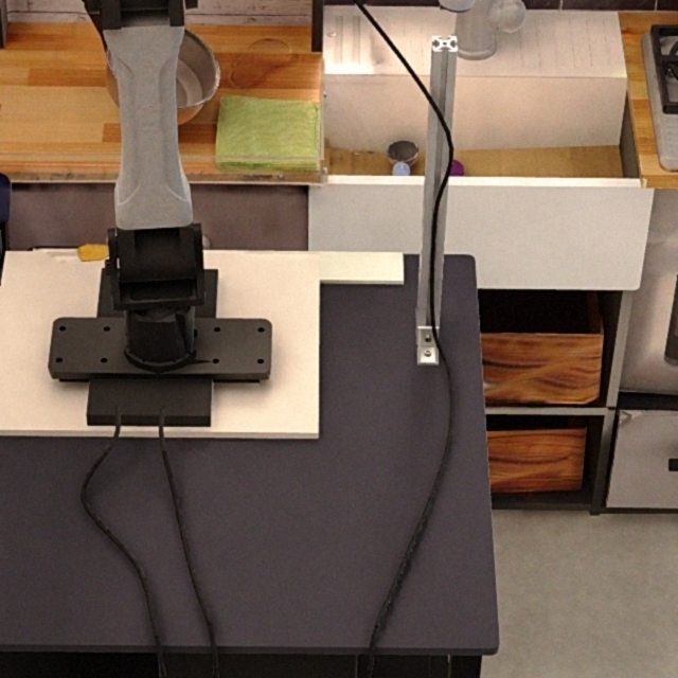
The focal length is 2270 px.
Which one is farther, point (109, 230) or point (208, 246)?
point (208, 246)

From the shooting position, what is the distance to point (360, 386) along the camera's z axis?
2.063 m

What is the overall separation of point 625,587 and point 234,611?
80.9 cm

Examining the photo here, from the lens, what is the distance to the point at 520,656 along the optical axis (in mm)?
2502

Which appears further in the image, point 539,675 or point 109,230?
point 539,675

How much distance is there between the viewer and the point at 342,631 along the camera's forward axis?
1.865 metres

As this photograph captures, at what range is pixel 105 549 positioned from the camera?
1.923 m

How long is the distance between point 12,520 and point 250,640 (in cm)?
24.2

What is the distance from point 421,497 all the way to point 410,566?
0.078 meters

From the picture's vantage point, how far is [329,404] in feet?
6.716

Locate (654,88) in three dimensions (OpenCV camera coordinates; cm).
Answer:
(32.6, -25.9, 234.7)

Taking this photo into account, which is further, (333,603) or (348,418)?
(348,418)

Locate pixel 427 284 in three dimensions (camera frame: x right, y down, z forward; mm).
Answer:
(80, -49, 2047)

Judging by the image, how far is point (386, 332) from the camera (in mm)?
2113

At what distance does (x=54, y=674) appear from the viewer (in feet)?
7.405

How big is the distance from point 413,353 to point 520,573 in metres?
0.569

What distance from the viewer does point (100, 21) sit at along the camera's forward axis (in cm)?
221.7

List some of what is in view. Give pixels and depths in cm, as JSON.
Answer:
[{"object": "tap lever", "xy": [509, 17], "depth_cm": 236.5}]
